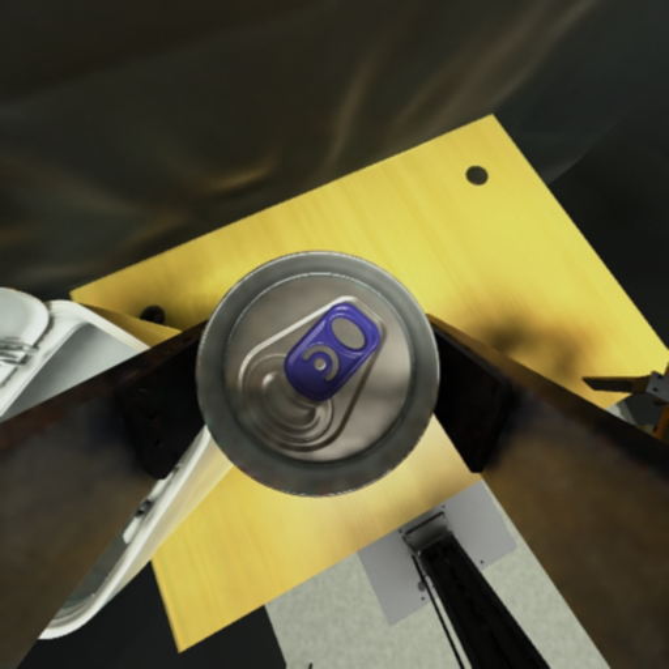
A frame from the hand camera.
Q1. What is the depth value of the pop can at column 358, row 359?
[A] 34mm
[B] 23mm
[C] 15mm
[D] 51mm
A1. D

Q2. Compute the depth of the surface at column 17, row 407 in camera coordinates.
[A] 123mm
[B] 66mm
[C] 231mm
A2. C

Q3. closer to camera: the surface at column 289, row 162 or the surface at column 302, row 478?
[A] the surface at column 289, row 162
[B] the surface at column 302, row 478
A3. B

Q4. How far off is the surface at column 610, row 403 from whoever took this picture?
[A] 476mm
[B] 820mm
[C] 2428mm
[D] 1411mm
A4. A

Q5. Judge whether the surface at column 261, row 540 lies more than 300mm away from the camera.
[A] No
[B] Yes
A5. B

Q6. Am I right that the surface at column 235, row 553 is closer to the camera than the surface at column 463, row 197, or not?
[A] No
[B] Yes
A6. B

